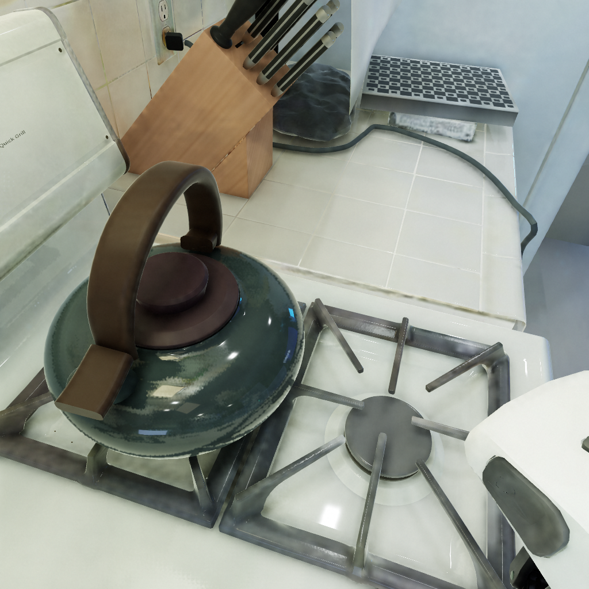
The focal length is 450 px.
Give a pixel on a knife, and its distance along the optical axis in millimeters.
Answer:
(294, 73), 546 millimeters

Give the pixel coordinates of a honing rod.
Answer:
(221, 38)

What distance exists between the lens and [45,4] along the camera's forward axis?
54.1 cm

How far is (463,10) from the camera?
942 millimetres

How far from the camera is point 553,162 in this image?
1.091 metres

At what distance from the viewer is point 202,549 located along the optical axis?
0.350 m

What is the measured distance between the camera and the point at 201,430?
1.062 ft

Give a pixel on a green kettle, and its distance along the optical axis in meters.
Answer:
(96, 317), 0.290 meters

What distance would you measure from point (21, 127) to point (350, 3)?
855mm

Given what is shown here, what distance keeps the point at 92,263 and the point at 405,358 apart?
347 millimetres

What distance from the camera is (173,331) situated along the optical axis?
338 mm

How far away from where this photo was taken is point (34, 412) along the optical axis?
0.427 m

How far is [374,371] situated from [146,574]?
0.282m

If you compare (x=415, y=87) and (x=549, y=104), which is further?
(x=549, y=104)

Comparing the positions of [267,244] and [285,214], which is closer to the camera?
[267,244]

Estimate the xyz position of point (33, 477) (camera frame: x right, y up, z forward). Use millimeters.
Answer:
(-220, -154, 382)

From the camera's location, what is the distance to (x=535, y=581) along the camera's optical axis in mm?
251

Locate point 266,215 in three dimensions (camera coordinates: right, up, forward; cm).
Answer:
(-4.0, 11.1, 64.1)

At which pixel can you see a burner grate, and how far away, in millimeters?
[186, 508], 361 millimeters

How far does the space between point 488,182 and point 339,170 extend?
246mm

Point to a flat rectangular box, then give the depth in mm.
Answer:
[392, 76], 897 mm

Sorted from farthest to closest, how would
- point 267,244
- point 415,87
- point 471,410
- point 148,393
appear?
1. point 415,87
2. point 267,244
3. point 471,410
4. point 148,393
